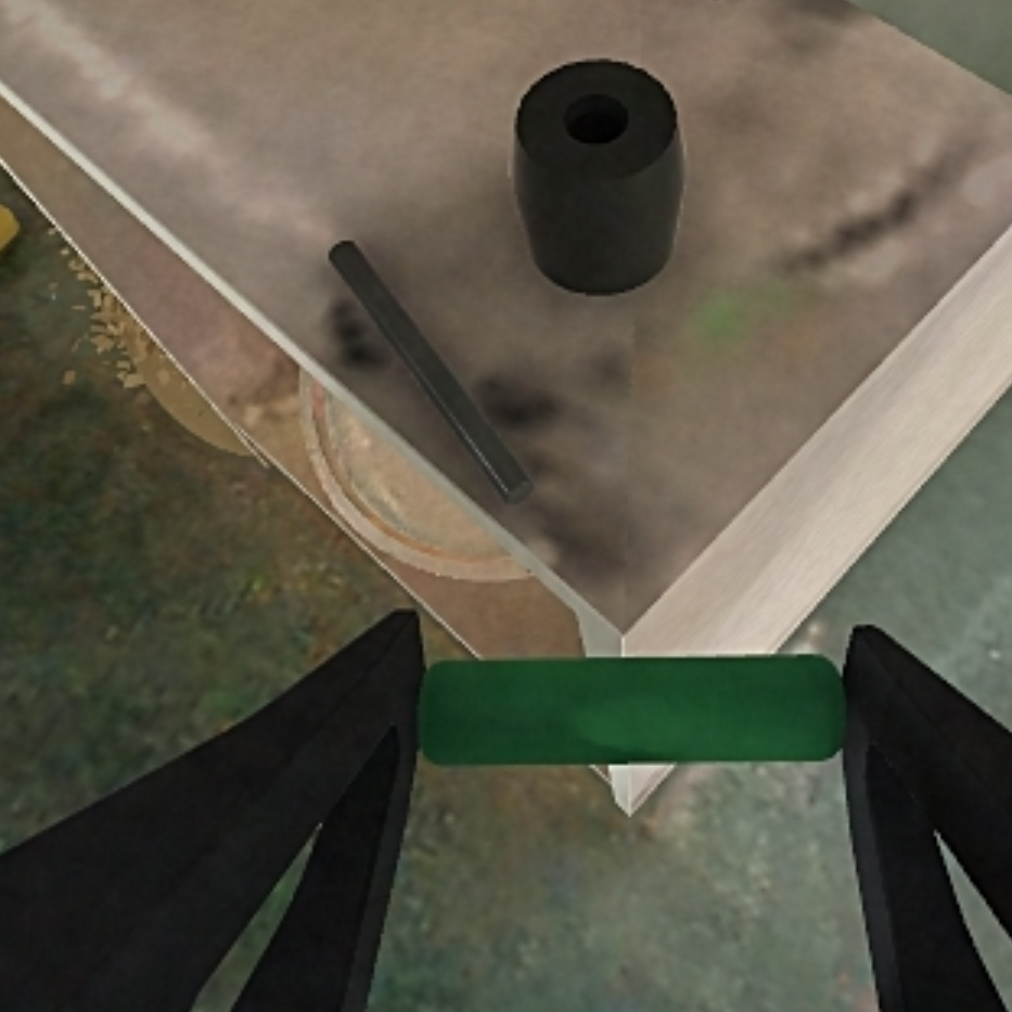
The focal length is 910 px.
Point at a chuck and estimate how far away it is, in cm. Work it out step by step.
Position in the image: (567, 141)
Edges: (511, 177), (686, 177)
Size in the image = 686 − 511 = 175 px
Actual size ≈ 4.9 cm
Depth = focal length × actual size / size in the image = 910 × 4.9 / 175 = 25.5 cm
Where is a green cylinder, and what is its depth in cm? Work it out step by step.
Position in the image: (785, 704)
Edges: (417, 713), (845, 707)
Size in the image = √((845 − 417)² + (713 − 707)²) = 428 px
Actual size ≈ 5.4 cm
Depth = focal length × actual size / size in the image = 910 × 5.4 / 428 = 11.5 cm
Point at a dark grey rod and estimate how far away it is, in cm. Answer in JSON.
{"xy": [466, 424], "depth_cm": 25.5}
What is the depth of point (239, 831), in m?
0.066
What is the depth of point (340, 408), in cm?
71.5
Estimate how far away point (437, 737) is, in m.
0.114
